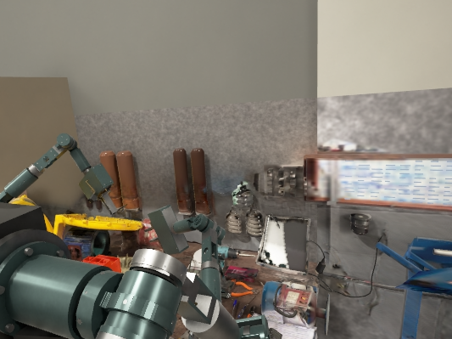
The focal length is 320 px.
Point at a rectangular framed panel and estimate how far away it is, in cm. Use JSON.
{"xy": [275, 251], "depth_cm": 132.6}
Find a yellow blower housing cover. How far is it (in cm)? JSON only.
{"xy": [123, 226], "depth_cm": 139.6}
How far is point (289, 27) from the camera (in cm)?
119.3
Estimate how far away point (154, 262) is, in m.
0.385
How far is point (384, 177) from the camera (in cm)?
115.9
